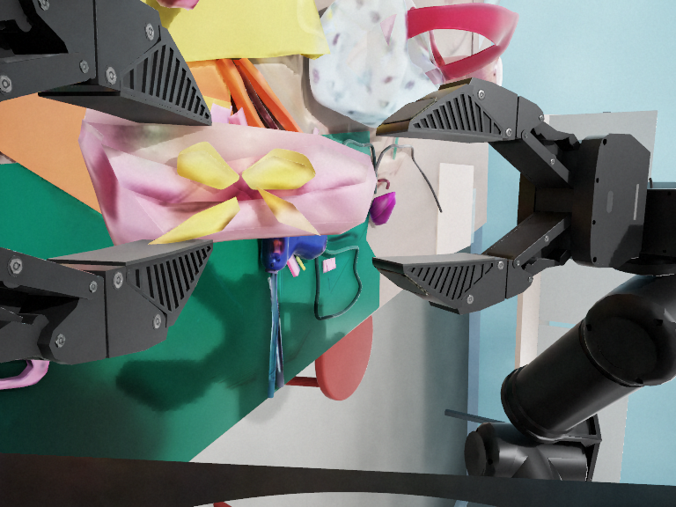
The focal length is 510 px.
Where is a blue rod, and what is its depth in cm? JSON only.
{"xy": [274, 343], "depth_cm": 56.1}
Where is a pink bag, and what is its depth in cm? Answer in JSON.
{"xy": [281, 194], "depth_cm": 21.3}
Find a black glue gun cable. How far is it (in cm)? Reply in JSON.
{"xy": [316, 305], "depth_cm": 63.7}
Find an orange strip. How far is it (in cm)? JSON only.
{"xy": [234, 75], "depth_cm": 47.1}
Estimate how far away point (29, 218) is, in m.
0.328
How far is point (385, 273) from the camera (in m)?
0.266
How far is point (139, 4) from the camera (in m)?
0.147
